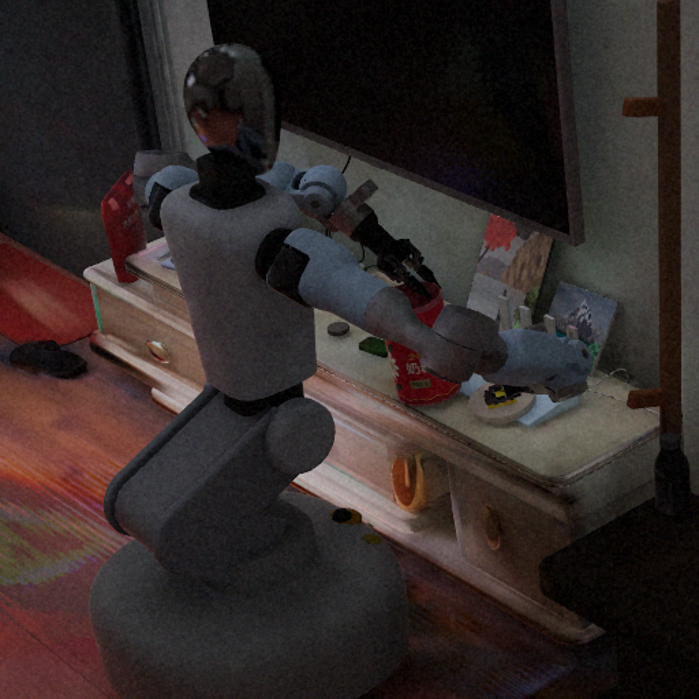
The cabinet drawer at (507, 531) and the black slipper at (22, 359) differ in depth, and the closer of them is the cabinet drawer.
The camera depth at the spot at (402, 141) is 14 feet.
Looking through the camera, the spot at (571, 374) is about 12 feet away.
Between the spot at (33, 698) and the spot at (649, 627), the more distant from the lens is the spot at (33, 698).
From the lens, the spot at (186, 92) is about 12 feet away.
Straight-line distance, the black slipper at (22, 359) to the cabinet drawer at (507, 531): 6 feet.
